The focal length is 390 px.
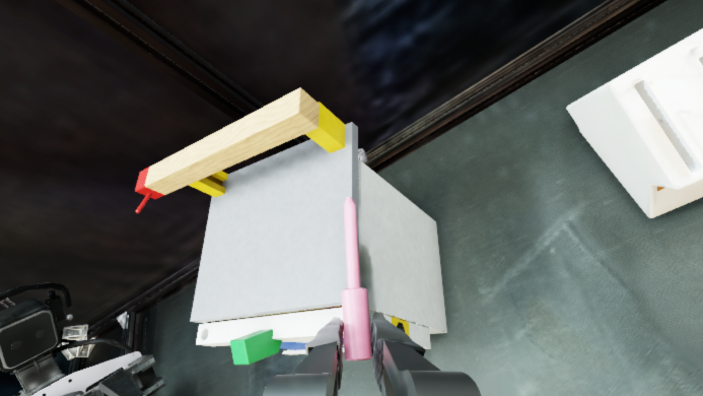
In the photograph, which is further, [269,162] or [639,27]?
[639,27]

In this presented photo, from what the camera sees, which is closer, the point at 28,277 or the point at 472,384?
the point at 472,384

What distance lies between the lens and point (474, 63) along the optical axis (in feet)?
1.258

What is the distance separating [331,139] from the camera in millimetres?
262

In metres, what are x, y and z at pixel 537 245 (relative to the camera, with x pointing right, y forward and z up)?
(0.152, 0.324, -0.039)

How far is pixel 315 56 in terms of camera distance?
0.337 meters

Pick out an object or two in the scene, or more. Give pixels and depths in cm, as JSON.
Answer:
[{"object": "pink rod", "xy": [354, 298], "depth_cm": 18.1}, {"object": "rail", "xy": [172, 171], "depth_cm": 29.7}]

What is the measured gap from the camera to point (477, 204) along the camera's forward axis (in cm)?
36.7

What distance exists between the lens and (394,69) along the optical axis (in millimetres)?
367

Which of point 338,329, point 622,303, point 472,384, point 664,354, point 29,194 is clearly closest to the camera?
point 472,384

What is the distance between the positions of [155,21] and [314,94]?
0.144 metres

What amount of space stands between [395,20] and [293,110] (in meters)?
0.150

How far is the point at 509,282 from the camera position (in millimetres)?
325

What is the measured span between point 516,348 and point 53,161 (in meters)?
0.447

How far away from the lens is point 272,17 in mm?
301

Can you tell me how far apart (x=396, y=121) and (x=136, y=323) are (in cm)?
52.0

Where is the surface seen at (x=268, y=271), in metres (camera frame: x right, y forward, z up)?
(-0.058, 0.268, -0.051)

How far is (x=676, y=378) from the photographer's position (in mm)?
250
